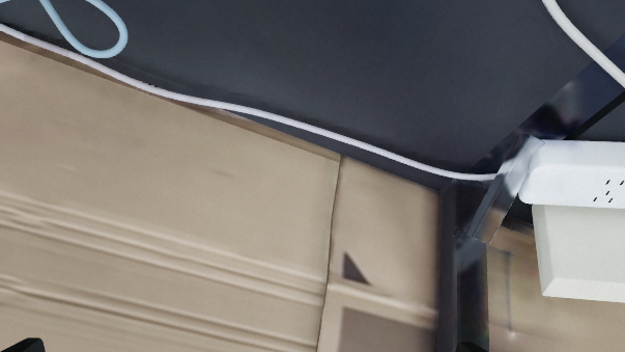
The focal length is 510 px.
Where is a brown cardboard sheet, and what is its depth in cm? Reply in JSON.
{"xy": [392, 309], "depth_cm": 48.4}
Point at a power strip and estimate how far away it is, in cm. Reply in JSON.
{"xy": [584, 172], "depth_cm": 46.2}
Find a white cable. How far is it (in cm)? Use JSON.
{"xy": [341, 137], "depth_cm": 49.7}
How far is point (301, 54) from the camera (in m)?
0.44
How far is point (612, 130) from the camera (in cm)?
46.2
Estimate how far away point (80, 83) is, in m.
0.49
